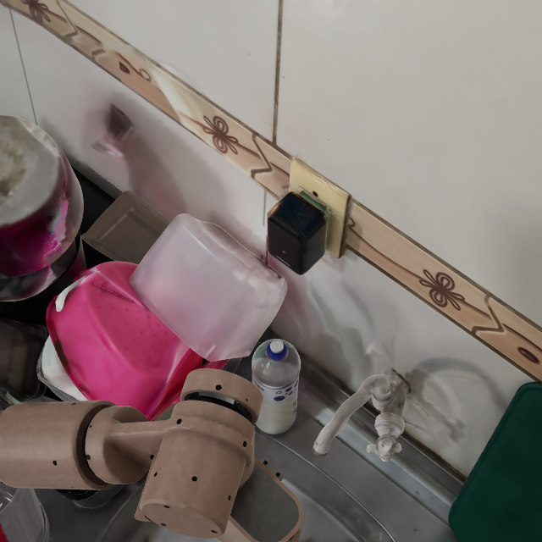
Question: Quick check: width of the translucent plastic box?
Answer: 17.4 cm

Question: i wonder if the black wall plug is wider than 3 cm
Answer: Yes

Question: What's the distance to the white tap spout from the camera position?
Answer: 114.9 cm

